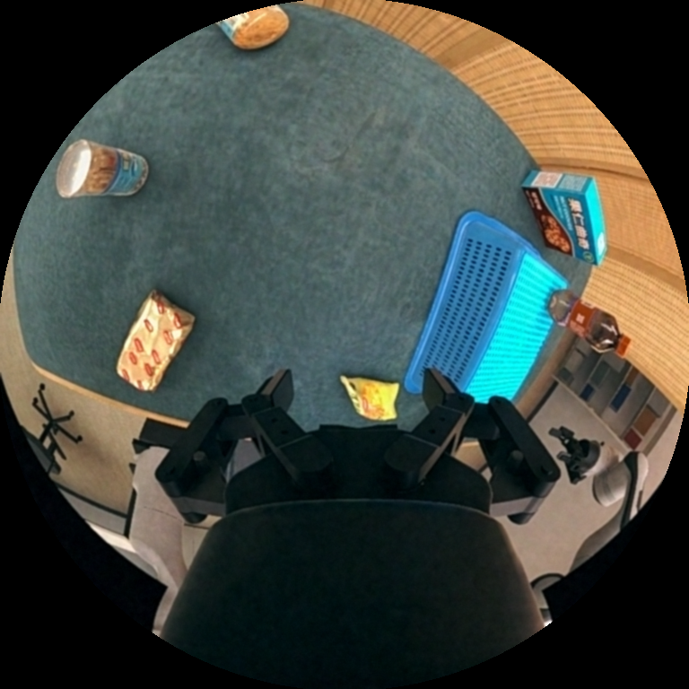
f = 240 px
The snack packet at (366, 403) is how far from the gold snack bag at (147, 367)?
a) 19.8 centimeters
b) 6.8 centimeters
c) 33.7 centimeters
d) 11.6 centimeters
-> c
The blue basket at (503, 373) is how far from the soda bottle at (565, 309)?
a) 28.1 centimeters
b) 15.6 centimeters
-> b
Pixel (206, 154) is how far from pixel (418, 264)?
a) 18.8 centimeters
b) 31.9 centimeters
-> b
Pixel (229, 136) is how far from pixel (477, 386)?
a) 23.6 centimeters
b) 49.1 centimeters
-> b
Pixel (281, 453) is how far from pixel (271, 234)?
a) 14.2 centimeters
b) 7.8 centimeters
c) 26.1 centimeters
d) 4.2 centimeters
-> c
